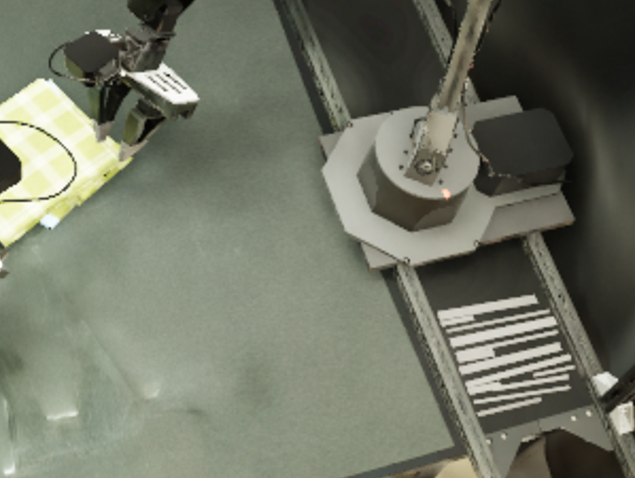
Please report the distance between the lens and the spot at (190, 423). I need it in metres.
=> 1.42 m
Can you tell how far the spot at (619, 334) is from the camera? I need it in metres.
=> 1.55 m
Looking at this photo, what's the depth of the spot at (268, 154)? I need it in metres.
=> 1.59 m
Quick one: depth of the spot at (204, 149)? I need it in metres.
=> 1.58 m
